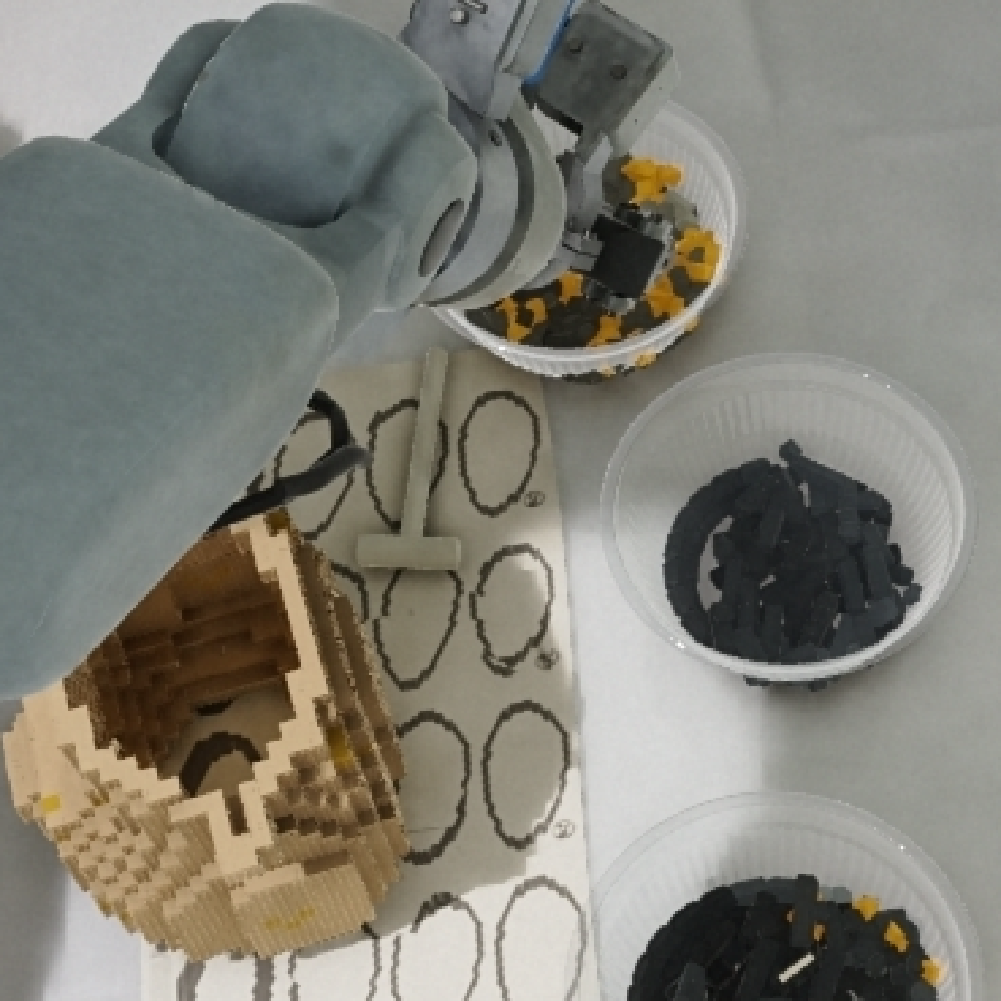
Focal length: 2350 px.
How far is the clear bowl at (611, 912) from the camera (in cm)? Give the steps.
Actual size ~ 14.7 cm
Opposite edges: (564, 995), (986, 995)
Apparent size = 986 - 564 = 422 px
Depth = focal length * actual size / apparent size = 2350 * 14.7 / 422 = 81.9 cm
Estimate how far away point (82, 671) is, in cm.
86.2
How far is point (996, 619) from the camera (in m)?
0.949
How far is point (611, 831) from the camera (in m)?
0.916
